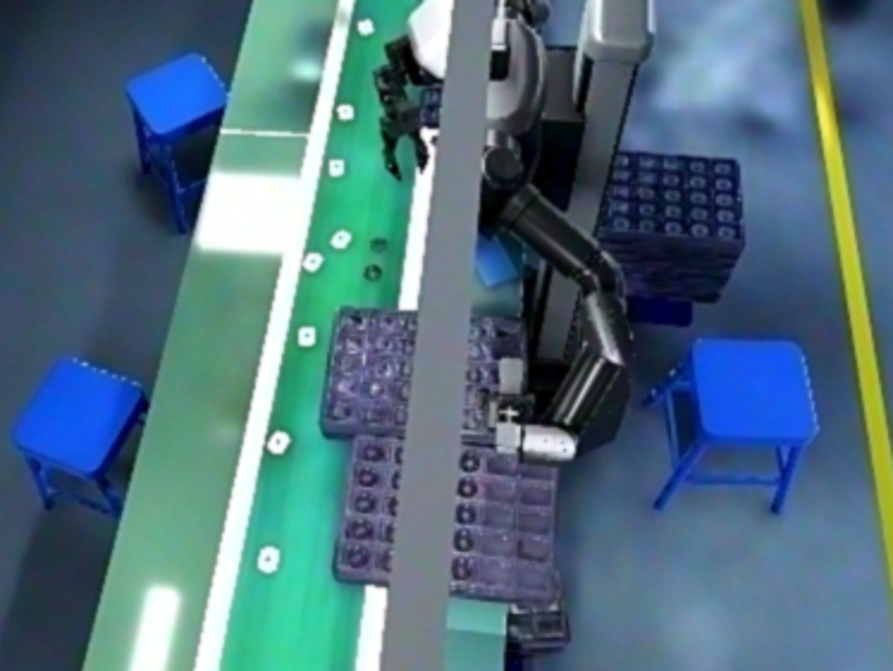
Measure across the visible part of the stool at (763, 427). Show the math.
True size ≈ 40.4 cm
Edge pixels: (666, 424), (816, 429)
Size in the image = sqrt((816 - 666)^2 + (429 - 424)^2) = 150 px
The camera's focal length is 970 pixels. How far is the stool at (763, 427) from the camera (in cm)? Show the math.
Distance from the camera = focal length * true size / size in the image = 970 * 40.4 / 150 = 261.3 cm
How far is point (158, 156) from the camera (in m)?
3.60
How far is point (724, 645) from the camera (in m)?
2.56
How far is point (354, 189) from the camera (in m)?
2.52
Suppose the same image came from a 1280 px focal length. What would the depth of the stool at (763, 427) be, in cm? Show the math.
Distance from the camera = focal length * true size / size in the image = 1280 * 40.4 / 150 = 344.7 cm
